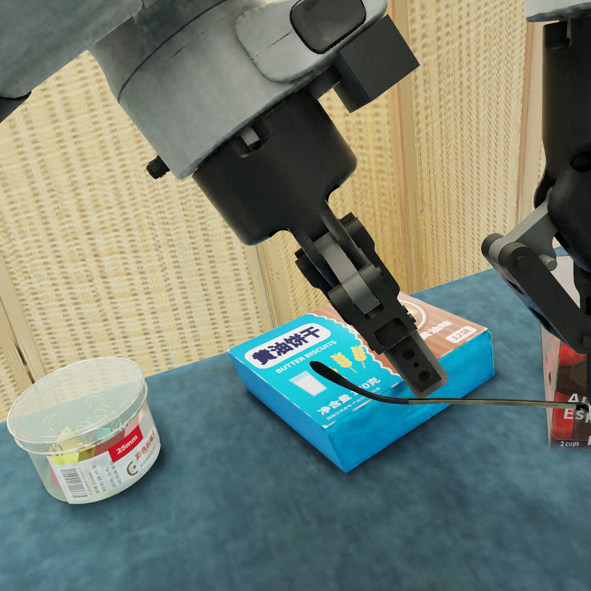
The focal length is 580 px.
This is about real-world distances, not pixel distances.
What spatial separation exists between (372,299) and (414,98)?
20.15 inches

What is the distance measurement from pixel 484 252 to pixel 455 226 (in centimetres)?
66.4

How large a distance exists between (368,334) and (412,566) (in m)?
0.148

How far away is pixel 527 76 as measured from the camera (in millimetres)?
1039

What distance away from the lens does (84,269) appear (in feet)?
3.529

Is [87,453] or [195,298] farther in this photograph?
[195,298]

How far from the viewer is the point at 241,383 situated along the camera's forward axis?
20.19 inches

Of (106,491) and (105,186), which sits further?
(105,186)

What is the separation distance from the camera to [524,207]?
1.163m

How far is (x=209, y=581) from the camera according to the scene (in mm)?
343

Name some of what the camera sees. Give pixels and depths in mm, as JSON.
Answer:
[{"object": "eyeglasses", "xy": [326, 374], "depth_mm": 286}]

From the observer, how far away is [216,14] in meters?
0.248

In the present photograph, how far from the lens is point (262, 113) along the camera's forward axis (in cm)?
26.8

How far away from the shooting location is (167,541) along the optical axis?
373 mm

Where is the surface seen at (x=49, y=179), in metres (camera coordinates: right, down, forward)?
(-0.421, -0.198, 0.995)

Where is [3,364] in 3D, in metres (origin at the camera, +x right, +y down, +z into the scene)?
(-0.536, 0.127, 1.069)

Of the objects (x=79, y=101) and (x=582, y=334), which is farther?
(x=79, y=101)

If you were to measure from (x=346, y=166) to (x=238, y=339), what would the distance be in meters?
1.028
